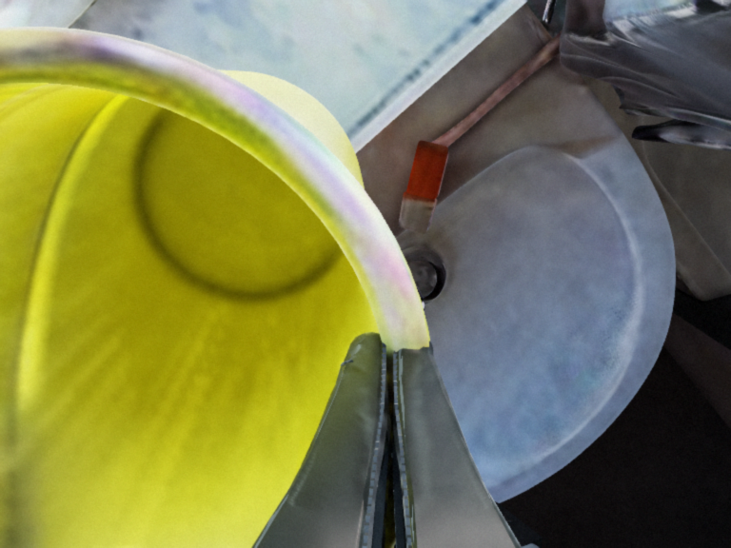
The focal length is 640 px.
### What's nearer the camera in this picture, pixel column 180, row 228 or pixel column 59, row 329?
pixel column 59, row 329

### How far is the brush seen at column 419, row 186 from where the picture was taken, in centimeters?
53.7 cm

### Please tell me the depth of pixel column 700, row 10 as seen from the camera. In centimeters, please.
23.7 cm

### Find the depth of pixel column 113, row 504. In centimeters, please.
14.3 cm

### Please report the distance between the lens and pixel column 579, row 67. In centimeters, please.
52.4 cm

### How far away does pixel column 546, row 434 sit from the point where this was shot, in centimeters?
65.9 cm

